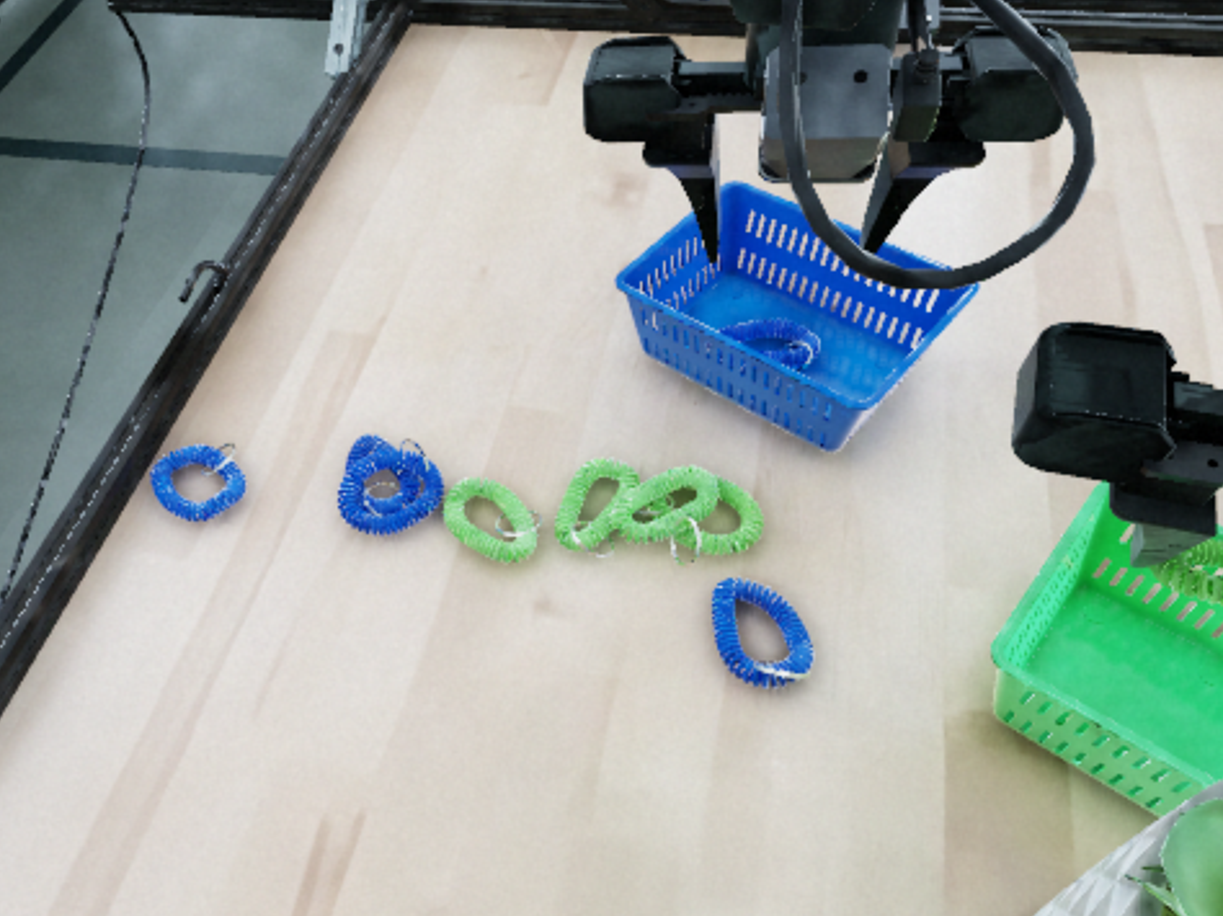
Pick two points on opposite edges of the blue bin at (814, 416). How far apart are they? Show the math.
Physical size ≈ 15.5 cm
Edges: (653, 243), (909, 371)
Size in the image = √((909 - 653)² + (371 - 243)²) = 286 px
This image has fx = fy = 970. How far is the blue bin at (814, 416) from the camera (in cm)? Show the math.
Distance = focal length × physical size / size in the image = 970 × 15.5 / 286 = 52.6 cm
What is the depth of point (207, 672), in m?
0.477
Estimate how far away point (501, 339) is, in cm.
59.4
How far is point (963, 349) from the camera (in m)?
0.549
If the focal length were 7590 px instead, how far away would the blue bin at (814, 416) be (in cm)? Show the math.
Distance = focal length × physical size / size in the image = 7590 × 15.5 / 286 = 411.3 cm
